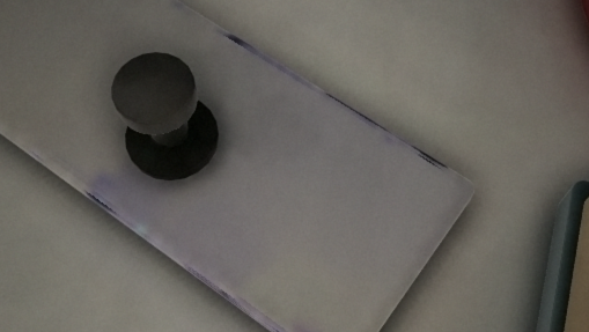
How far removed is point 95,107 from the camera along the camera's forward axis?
16.2 cm

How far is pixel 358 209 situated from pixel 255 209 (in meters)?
0.021

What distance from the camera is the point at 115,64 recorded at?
0.547ft

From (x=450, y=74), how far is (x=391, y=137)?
0.028 meters

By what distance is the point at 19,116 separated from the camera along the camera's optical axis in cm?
16.1

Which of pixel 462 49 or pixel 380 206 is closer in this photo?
pixel 380 206

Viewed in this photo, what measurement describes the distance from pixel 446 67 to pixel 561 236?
5.1 centimetres

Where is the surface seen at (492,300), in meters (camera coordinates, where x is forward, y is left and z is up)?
(0.149, -0.041, -0.028)

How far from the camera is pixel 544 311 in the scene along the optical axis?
0.141 m

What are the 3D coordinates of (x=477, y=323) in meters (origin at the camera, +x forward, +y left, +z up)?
(0.147, -0.038, -0.032)

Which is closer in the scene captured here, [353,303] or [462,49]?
[353,303]

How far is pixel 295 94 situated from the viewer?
16.2 centimetres

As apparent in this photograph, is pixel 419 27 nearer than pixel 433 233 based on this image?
No

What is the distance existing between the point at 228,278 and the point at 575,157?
8.2 centimetres

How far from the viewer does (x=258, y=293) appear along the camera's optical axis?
0.142 meters

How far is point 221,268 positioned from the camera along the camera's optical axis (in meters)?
0.145

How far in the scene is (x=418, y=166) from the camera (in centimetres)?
15.3

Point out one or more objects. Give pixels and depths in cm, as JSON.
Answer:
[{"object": "dark grey knob", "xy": [155, 104], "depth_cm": 13.5}]
